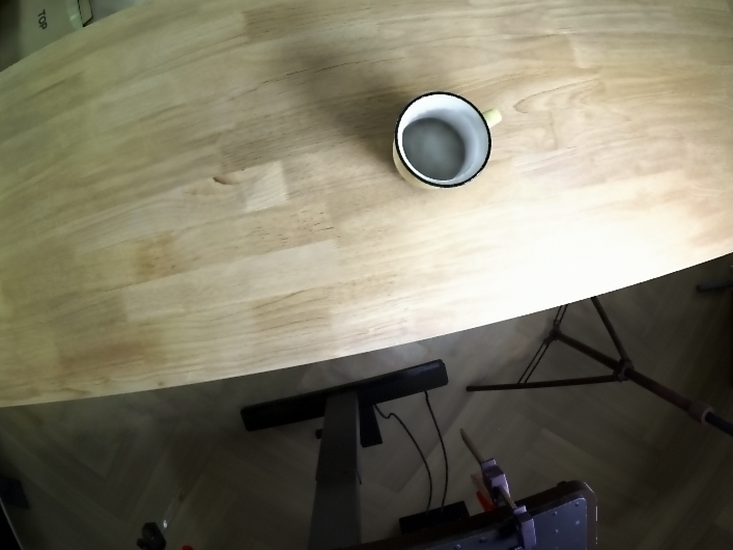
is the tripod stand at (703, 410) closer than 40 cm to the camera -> No.
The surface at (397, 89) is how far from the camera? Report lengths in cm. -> 48.3 cm.
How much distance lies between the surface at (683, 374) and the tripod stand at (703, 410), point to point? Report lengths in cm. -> 94.8 cm.
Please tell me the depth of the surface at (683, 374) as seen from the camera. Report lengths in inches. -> 50.5 in.
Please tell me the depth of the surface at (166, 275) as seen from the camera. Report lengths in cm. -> 49.5 cm.
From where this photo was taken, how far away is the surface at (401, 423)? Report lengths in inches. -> 49.0 in.
